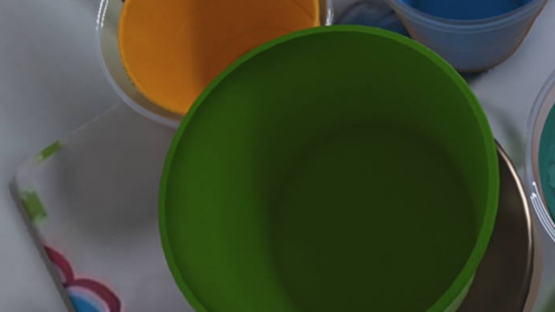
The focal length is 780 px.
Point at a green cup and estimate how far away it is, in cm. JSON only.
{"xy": [347, 180], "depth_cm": 17.1}
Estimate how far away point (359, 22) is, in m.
0.342
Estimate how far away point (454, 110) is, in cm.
13.9
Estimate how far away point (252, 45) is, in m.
0.343
